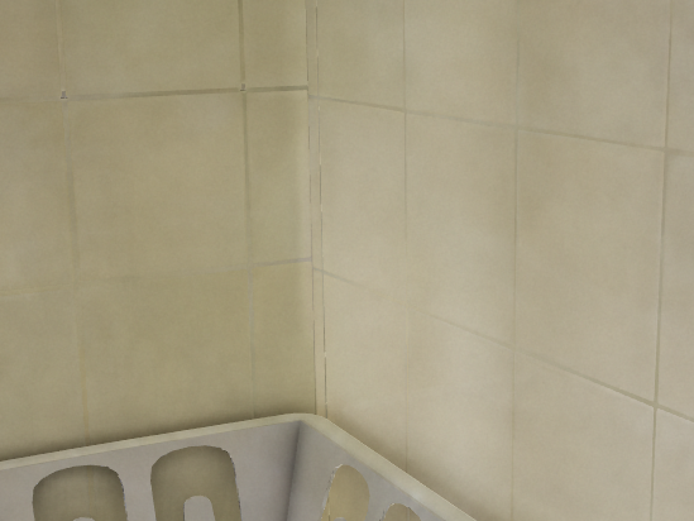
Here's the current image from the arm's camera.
(1) how far the spot at pixel (459, 113) from the spot at pixel (156, 424)
A. 123.8 cm
B. 252.6 cm
C. 60.7 cm
D. 29.7 cm
Solution: D
(2) how far the spot at pixel (345, 204) from the spot at pixel (24, 70)
A. 10.9 cm
B. 20.3 cm
Solution: B
(3) how far the spot at pixel (692, 280) from the spot at pixel (593, 192)
A. 7.4 cm
B. 4.1 cm
Solution: A
(4) From the camera's point of view, is the spot at pixel (156, 424) more than 200 cm away?
A. No
B. Yes
Solution: A
